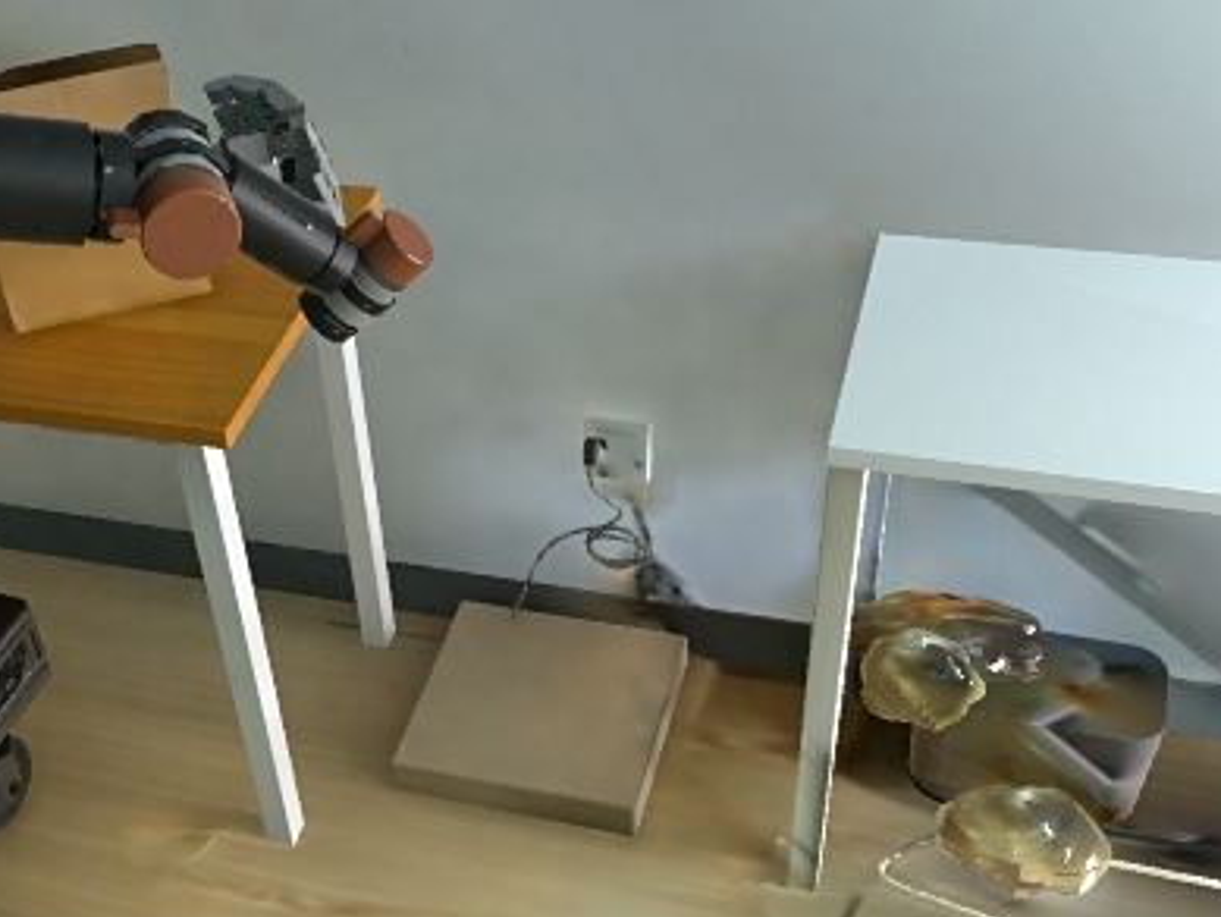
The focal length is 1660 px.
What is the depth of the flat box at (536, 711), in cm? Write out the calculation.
Physical size ≈ 34.7 cm
Opposite edges: (423, 689), (664, 737)
Size in the image = √((664 − 423)² + (737 − 689)²) = 246 px
Distance = focal length × physical size ÷ size in the image = 1660 × 34.7 ÷ 246 = 234.2 cm
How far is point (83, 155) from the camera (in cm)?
139.8
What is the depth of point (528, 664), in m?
2.384
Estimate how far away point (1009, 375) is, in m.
1.657
